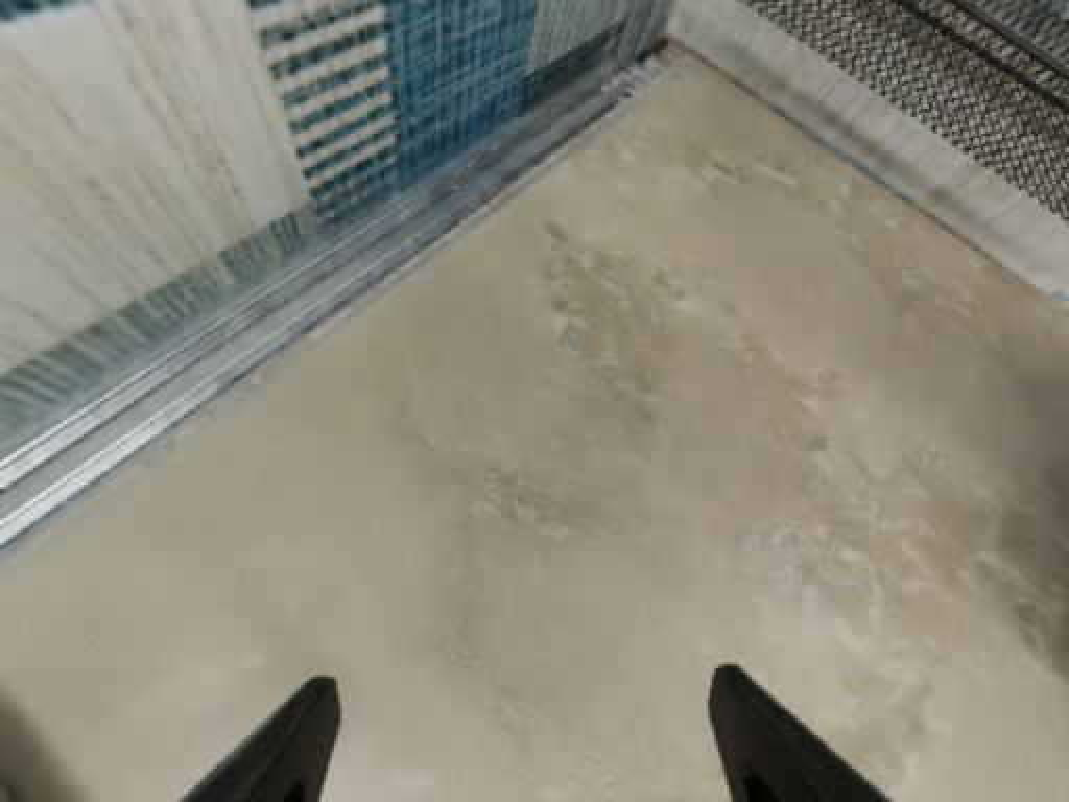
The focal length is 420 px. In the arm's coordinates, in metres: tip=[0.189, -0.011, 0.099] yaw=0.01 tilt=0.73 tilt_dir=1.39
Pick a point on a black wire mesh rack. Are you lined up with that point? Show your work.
Black wire mesh rack: at (1051, 61)
Where the gripper would land if lowered vertically: (484, 631)
Gap right in the image ≈ 0.256 m
Gap up in the image ≈ 0.250 m
Image right, in the arm's axes = (cos(yaw), sin(yaw)) = (cos(0.01), sin(0.01)) = (1.000, 0.010)
Image up, in the arm's axes = (-sin(yaw), cos(yaw)) = (-0.010, 1.000)
Move = gap right × image right + gap up × image up = 0.256 × (1.000, 0.010) + 0.250 × (-0.010, 1.000) = (0.254, 0.253) m
New position = tip + move = (0.189, -0.011) + (0.254, 0.253) = (0.443, 0.242) m
Length of the move = √(0.254² + 0.253²) = 0.359 m
Lined up (within 0.02 m)? 0.359 ≥ 0.02, so no
